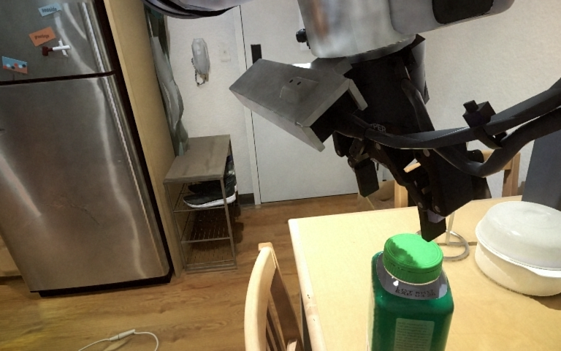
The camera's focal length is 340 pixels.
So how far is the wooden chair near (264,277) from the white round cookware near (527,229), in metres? 0.56 m.
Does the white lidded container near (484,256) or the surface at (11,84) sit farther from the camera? The surface at (11,84).
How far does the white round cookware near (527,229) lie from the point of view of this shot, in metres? 0.70 m.
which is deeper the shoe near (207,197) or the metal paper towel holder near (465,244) The shoe.
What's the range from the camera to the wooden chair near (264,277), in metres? 0.71 m.
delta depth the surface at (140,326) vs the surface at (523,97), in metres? 0.45 m.
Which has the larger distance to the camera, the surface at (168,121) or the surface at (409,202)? The surface at (168,121).
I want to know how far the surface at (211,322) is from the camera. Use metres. 1.68 m.
